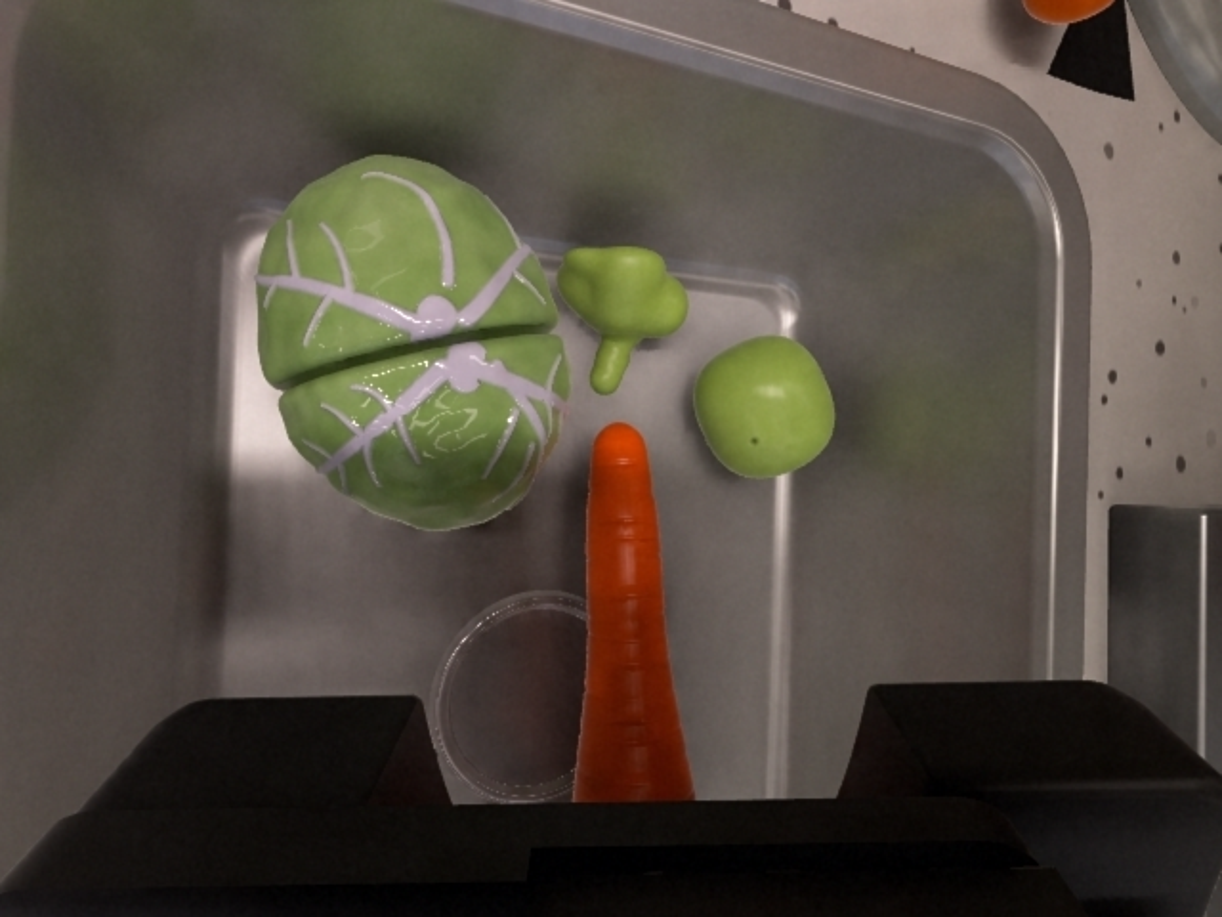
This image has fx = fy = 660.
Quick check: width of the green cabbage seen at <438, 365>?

4.9 cm.

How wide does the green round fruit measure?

3.2 cm.

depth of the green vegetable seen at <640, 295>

14.9 cm.

